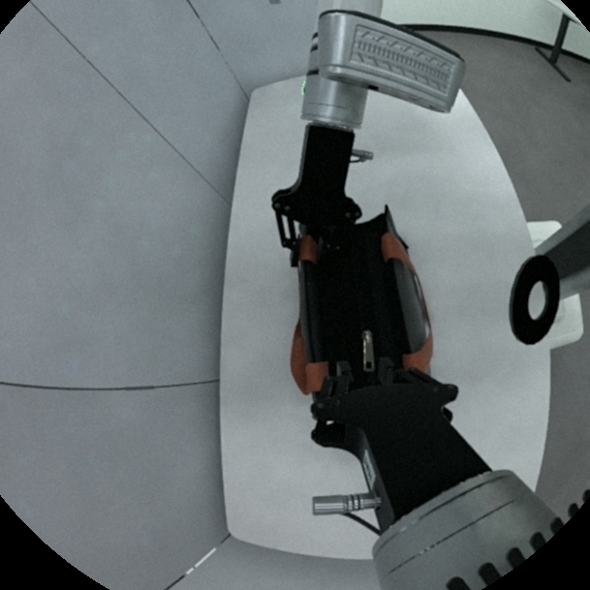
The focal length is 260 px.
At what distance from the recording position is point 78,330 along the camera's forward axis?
219mm

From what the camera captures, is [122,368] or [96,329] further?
[122,368]

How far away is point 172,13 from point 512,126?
1.94 m

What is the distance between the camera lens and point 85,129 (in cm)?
20.3

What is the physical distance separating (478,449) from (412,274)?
0.32 meters

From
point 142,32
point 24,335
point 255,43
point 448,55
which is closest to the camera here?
point 448,55

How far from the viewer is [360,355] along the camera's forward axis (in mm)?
241

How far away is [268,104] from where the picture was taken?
571 mm

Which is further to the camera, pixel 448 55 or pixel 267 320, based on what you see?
pixel 267 320

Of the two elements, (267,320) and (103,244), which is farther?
(267,320)

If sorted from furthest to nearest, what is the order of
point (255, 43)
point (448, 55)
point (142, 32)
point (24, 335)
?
point (255, 43), point (142, 32), point (24, 335), point (448, 55)

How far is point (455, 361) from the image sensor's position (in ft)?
1.12

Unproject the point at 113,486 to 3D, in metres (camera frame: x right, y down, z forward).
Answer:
(-0.227, 0.255, 0.209)

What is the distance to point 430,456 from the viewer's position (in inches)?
3.19

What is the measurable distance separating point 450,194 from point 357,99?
0.33 m

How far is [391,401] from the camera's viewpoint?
0.424 ft

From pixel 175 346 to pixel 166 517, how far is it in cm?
30.1

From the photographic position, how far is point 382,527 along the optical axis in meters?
0.07

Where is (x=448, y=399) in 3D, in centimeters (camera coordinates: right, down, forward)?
(8.5, 6.1, 12.0)

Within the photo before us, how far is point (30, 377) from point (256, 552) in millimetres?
544

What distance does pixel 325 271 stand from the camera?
0.988ft

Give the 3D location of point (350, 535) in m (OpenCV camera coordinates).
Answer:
(0.097, 0.441, 0.320)

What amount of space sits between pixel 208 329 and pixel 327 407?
39.8 cm
